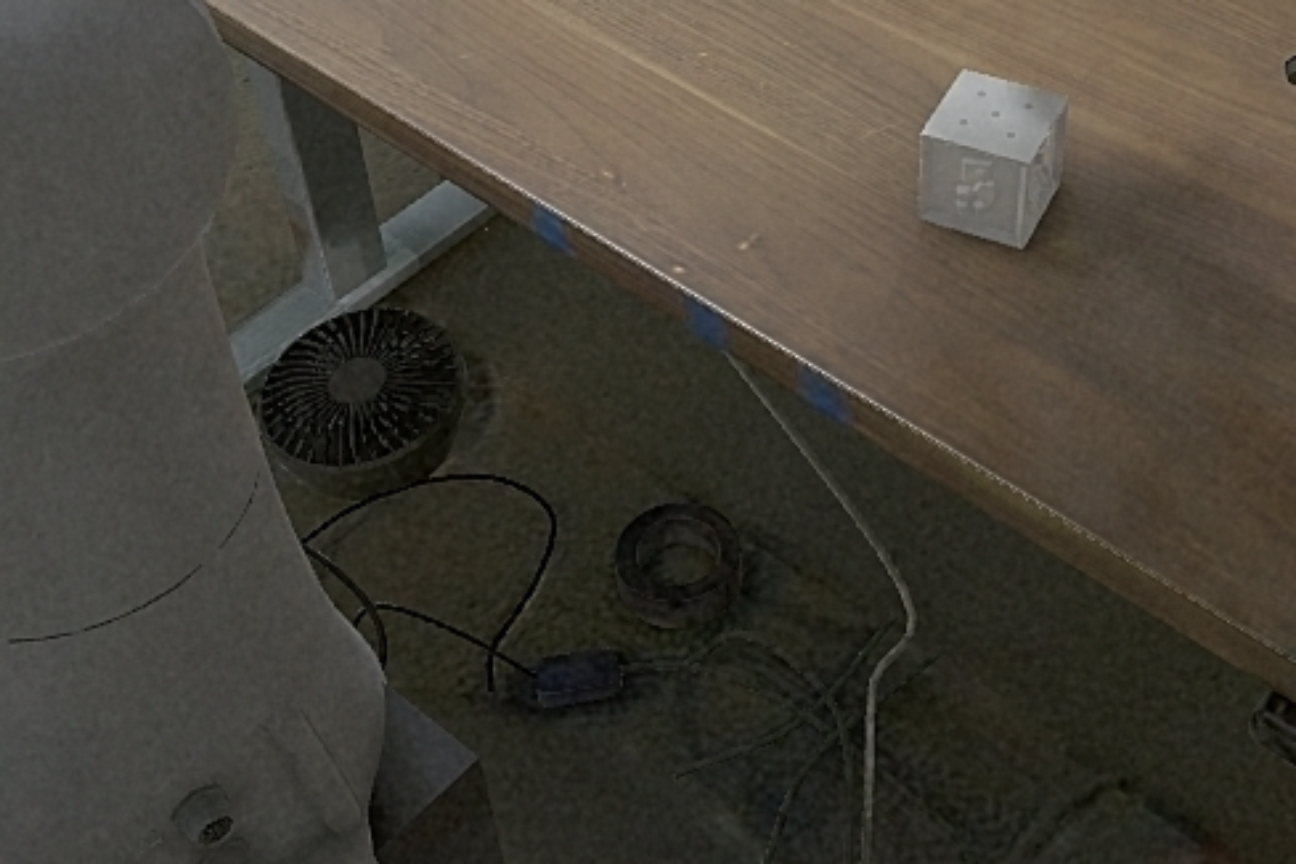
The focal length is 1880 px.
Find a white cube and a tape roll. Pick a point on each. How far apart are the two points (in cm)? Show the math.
White cube: at (987, 128), depth ≈ 85.3 cm
Tape roll: at (716, 597), depth ≈ 175.6 cm
Difference in the image plane ≈ 43.1 cm
Depth difference = 175.6 - 85.3 = 90.3 cm
Straight-line distance = √(difference in the image plane² + depth difference²) = √(43.1² + 90.3²) = 100.1 cm
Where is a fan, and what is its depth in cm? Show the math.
Position in the image: (311, 422)
Edges: (265, 440), (465, 365)
Span in the image = √((465 - 265)² + (440 - 365)²) = 214 px
Actual span ≈ 20.6 cm
Depth = focal length · actual span / span in the image = 1880 · 20.6 / 214 = 181.0 cm
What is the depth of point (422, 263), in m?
2.10
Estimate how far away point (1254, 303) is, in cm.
84.7
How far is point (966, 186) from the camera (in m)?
0.86
